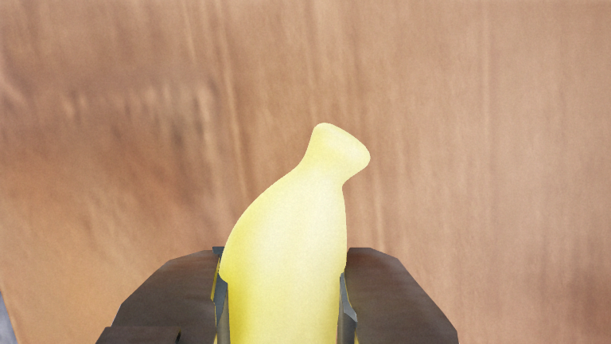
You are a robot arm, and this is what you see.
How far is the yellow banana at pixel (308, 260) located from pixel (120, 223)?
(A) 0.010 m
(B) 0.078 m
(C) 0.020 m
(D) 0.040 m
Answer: B
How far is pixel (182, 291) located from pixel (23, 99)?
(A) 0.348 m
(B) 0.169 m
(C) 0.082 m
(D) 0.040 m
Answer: C
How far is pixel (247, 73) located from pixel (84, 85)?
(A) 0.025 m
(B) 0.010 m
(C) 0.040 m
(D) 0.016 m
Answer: C
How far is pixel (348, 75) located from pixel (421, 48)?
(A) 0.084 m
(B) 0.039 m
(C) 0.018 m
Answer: C
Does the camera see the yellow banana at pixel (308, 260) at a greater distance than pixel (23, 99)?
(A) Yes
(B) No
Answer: B
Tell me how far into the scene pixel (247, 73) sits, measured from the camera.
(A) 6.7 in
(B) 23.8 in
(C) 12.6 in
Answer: A
